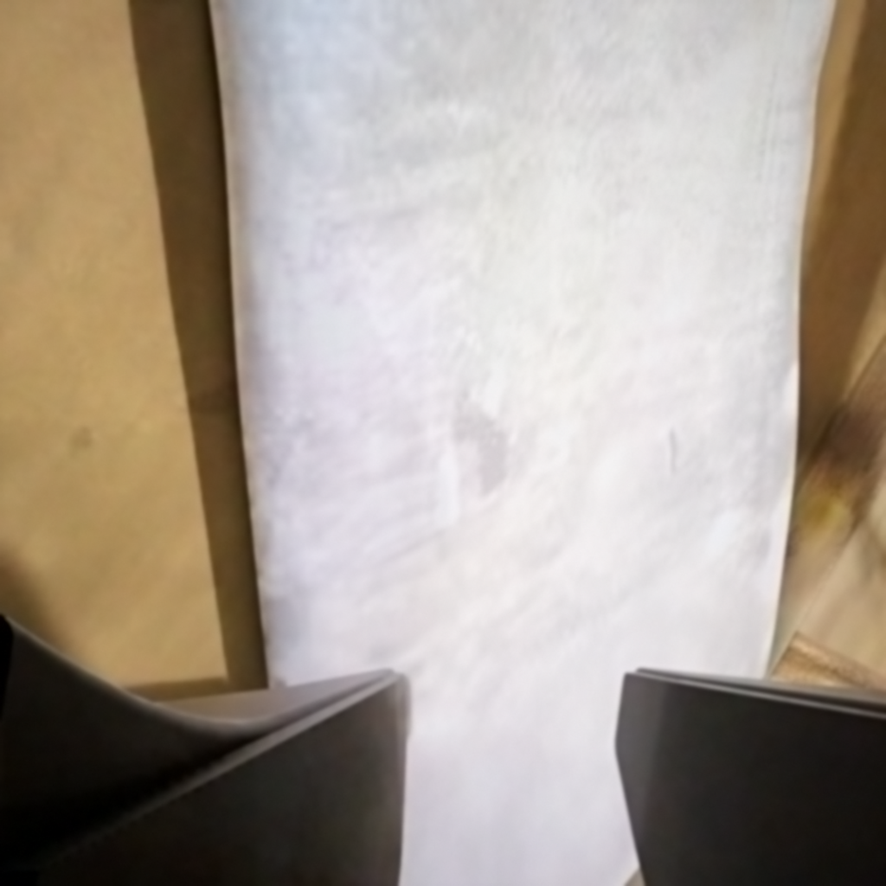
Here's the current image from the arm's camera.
**How far would the fingers have to move in a straight line to touch pixel (131, 292)?
1. 2.4 inches 2. 1.6 inches**
1

**In a straight line, how far is pixel (351, 212) from the fingertips?
1. 1.3 inches 2. 2.1 inches 3. 0.8 inches 4. 3.5 inches**
2

**To center the gripper on pixel (669, 279), go left or right?
1. right 2. left**
1

